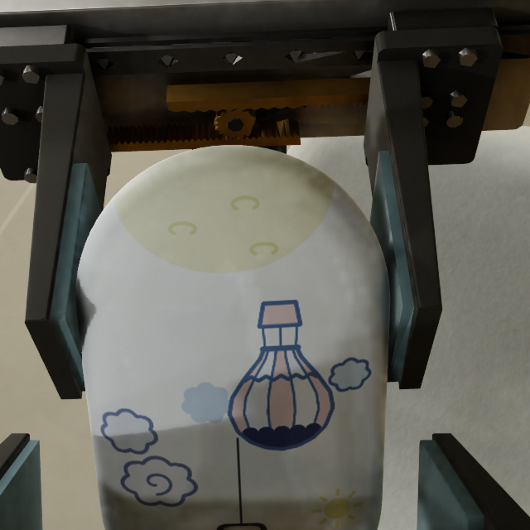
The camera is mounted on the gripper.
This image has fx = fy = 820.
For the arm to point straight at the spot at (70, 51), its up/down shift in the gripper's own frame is 3.8in up.
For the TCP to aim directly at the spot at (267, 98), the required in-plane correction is 0.3in to the right and 3.5in up.
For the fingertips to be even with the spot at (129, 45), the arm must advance 1.1in.
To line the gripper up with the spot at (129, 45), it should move 0.9in to the left and 3.9in up.
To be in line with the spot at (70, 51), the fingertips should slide 1.4in to the left.
